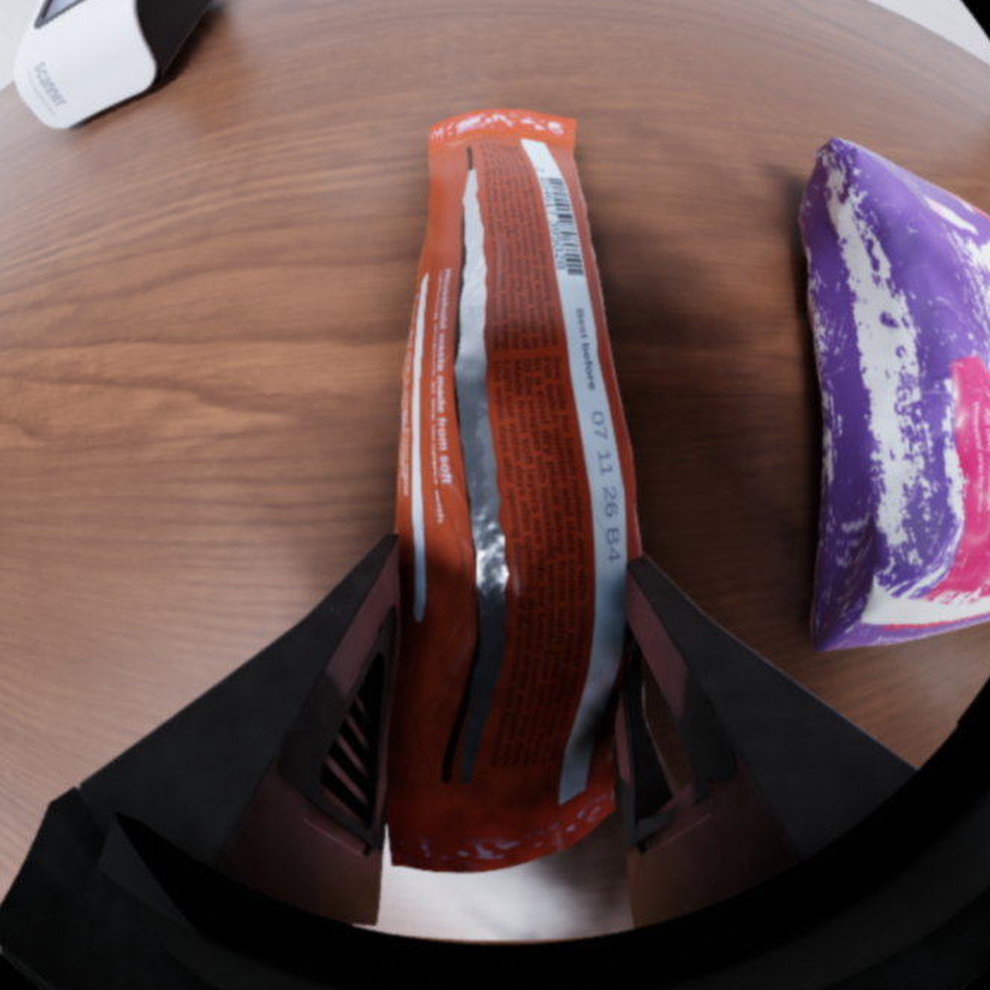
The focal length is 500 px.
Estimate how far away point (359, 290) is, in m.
0.13
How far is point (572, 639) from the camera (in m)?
0.08
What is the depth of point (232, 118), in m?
0.16
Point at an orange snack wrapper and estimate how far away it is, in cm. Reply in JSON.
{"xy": [547, 500], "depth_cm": 8.3}
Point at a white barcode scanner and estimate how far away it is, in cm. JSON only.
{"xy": [133, 23], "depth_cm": 12.7}
